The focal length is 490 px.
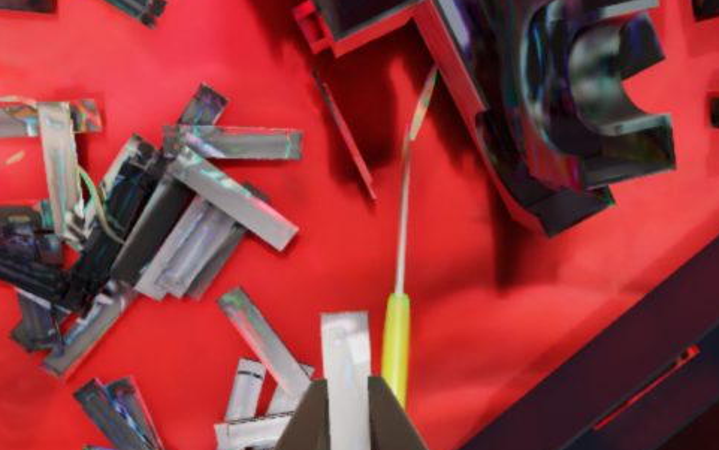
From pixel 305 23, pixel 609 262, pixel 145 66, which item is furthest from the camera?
pixel 609 262

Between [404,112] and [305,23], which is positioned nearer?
[305,23]

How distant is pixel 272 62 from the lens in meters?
0.154

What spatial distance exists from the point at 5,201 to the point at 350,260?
11.3cm

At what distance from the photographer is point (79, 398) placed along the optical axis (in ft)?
0.564

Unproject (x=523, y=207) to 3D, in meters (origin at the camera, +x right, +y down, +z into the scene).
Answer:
(0.049, -0.006, 0.149)

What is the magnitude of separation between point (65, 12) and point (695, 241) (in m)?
0.221

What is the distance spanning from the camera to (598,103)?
0.117 m

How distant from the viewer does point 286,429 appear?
0.084m

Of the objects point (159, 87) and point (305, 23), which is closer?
point (305, 23)

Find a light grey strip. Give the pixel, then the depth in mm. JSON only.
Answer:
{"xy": [247, 428], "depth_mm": 176}

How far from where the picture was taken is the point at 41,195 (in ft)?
0.525

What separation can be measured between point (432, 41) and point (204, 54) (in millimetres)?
71

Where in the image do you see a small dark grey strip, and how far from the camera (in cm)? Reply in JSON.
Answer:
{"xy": [50, 332], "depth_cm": 16.5}

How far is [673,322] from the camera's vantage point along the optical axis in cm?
15.9

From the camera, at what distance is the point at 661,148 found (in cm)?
10.9

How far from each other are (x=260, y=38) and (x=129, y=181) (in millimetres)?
61

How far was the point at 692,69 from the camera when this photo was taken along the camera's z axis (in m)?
0.160

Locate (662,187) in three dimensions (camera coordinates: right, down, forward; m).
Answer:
(0.104, -0.013, 0.168)
